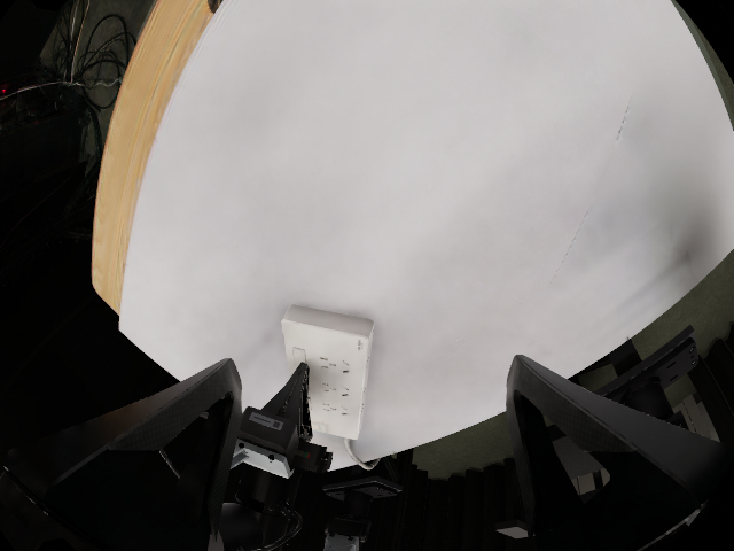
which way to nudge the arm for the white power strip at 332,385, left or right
Left.
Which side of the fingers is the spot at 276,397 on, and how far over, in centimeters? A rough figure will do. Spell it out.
Left by nine centimetres.
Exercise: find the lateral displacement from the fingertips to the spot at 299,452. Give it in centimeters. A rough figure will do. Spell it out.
Left by six centimetres.
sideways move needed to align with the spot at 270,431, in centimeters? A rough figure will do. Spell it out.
Left by seven centimetres.
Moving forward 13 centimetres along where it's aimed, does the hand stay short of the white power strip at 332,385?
Yes.
